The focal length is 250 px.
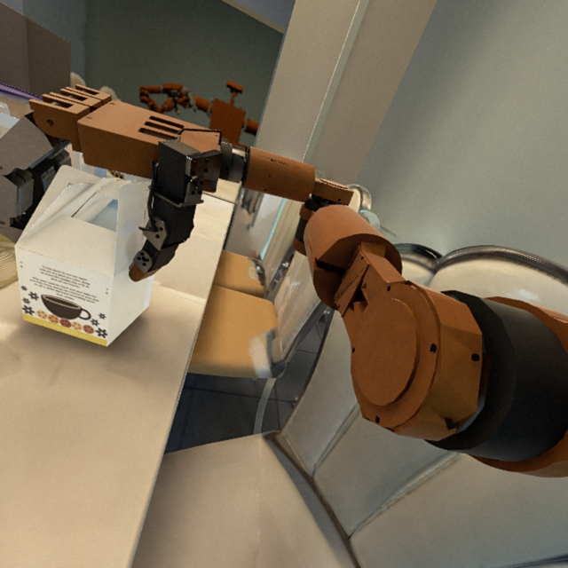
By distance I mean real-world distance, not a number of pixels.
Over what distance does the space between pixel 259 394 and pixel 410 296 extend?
124.5 centimetres

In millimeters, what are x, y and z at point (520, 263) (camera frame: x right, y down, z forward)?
(309, -27, 329)

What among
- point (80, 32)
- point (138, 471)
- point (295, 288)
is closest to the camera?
point (138, 471)

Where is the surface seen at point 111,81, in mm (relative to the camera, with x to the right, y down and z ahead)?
(-746, -877, 1091)

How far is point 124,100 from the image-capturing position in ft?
3.70

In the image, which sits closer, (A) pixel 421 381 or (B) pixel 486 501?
(A) pixel 421 381

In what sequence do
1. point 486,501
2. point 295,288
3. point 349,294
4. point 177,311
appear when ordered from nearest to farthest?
point 349,294 < point 486,501 < point 177,311 < point 295,288

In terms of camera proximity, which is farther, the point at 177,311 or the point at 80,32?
the point at 80,32

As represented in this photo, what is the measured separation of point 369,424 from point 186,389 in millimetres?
919

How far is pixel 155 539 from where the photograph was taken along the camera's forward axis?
37.7 cm

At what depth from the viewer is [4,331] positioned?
0.999ft

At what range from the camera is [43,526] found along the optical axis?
0.612 ft

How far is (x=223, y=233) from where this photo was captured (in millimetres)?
888

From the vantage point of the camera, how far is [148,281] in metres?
0.37

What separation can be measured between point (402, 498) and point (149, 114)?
0.64 meters

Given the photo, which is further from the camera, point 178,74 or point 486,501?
point 178,74

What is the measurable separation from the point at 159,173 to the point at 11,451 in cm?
27.2

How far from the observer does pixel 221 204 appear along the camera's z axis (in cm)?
125.8

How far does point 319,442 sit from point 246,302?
61.7 cm

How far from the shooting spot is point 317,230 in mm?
241

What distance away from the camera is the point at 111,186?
0.29 metres

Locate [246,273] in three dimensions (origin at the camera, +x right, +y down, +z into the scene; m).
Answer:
(-0.189, -0.051, 1.263)

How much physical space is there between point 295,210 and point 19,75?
1.23 metres
